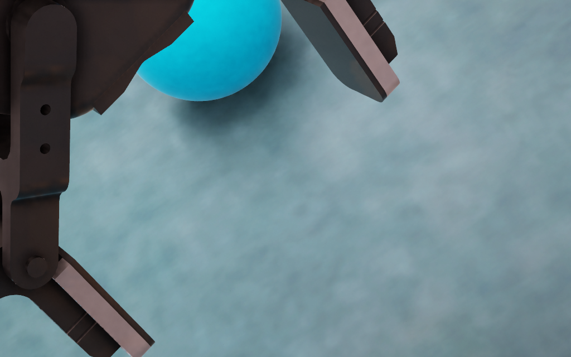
Depth reading at the surface at (x=74, y=4)? Give it in centimetres. Number only.
=> 33.1
I'd like the distance from the camera to the surface at (x=24, y=187). Give it in centimetres. Number only.
=> 33.2
closest to cam between the surface at (x=221, y=32) and the surface at (x=26, y=195)?
=> surface at (x=26, y=195)
I'm checking: the surface at (x=363, y=48) further than 70 centimetres from the camera?
=> Nope
How far is the surface at (x=24, y=187) away from the surface at (x=74, y=4)? Give it in centimetres. Number only.
=> 4.2
